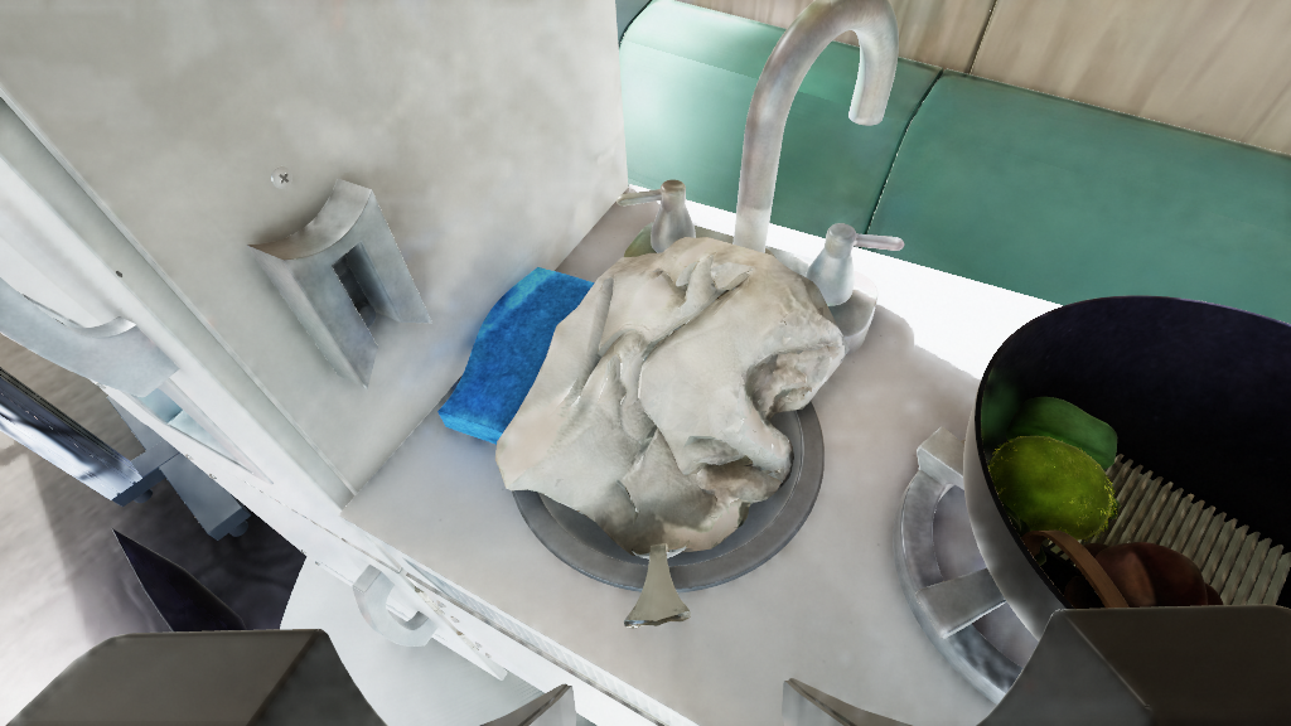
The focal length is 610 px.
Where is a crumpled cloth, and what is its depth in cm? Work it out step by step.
Location: (673, 436)
Endpoints: (605, 533), (751, 249)
Apparent span = √((751 - 605)² + (533 - 249)²) = 319 px
Physical span ≈ 16.1 cm
Distance from the camera = focal length × physical span / apparent span = 610 × 16.1 / 319 = 30.8 cm
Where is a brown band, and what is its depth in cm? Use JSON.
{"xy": [1089, 564], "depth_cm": 20.6}
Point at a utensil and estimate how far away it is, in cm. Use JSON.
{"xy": [656, 603], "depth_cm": 20.8}
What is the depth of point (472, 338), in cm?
35.1
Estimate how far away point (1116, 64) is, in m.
1.15
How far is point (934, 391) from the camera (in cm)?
33.3
